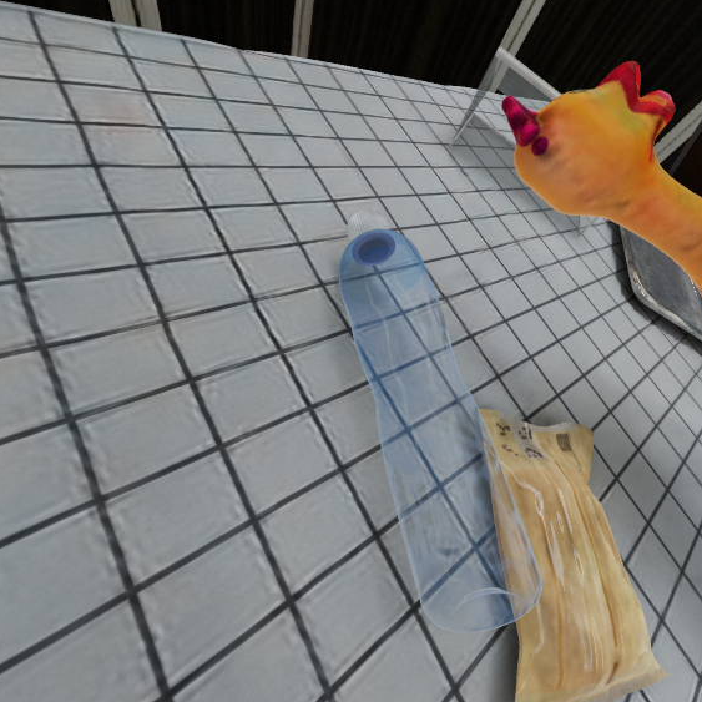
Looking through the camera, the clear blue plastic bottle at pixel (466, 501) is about 11.6 centimeters away.
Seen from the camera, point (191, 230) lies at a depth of 22.0 centimeters.
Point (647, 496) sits 20.5 centimeters from the camera.
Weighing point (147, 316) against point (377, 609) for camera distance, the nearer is point (377, 609).
